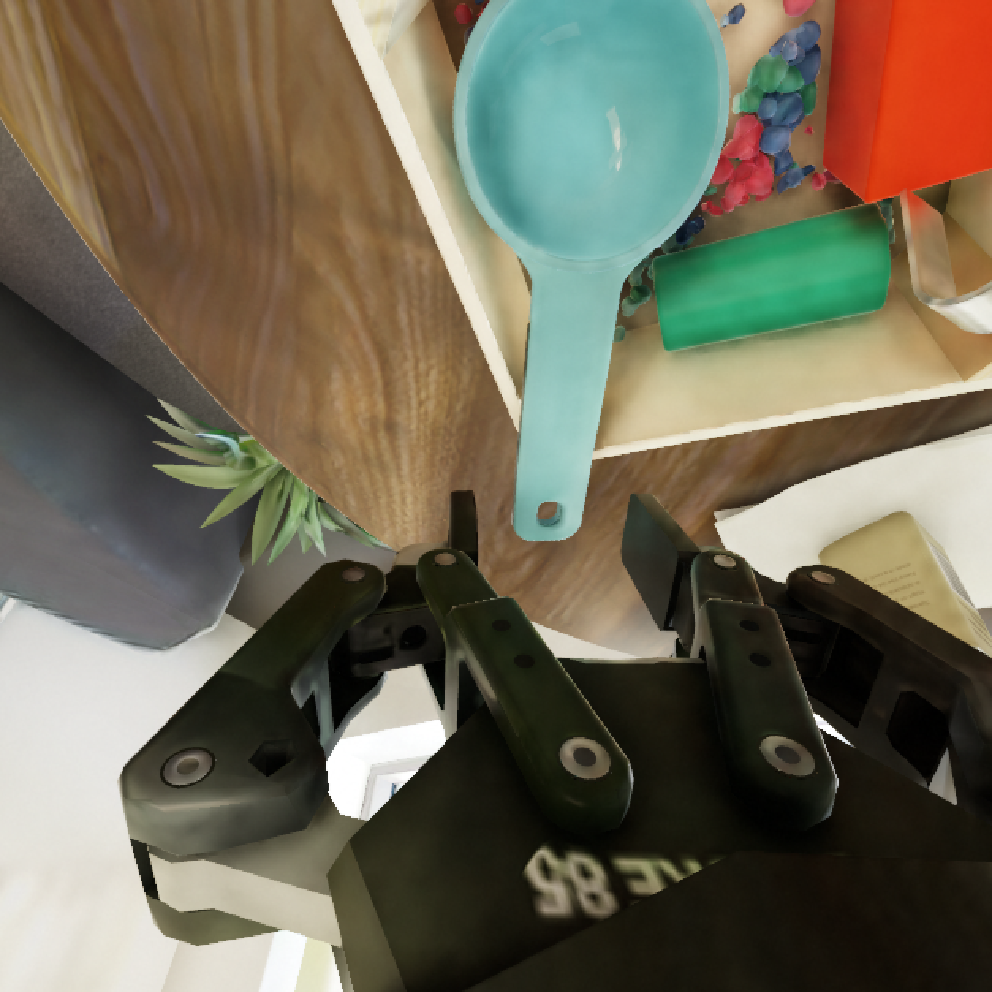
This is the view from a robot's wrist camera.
The z-distance from the camera to the teal scoop at [573, 40] is fifteen centimetres.
From the hand camera's perspective, the teal scoop at [573, 40] is offset from the gripper centerline by twelve centimetres up.
Taken left-right from the claw, the gravel at [796, 97] is located six centimetres right.
To bring the jaws onto the gravel at [796, 97] vertically in the wrist view, the gripper should travel eleven centimetres up.
The gap between the jaw tips and the napkins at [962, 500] is about twenty centimetres.
Measured from the fingertips, the point at [78, 144] is nineteen centimetres away.
Measured from the fingertips, the point at [424, 358] is ten centimetres away.
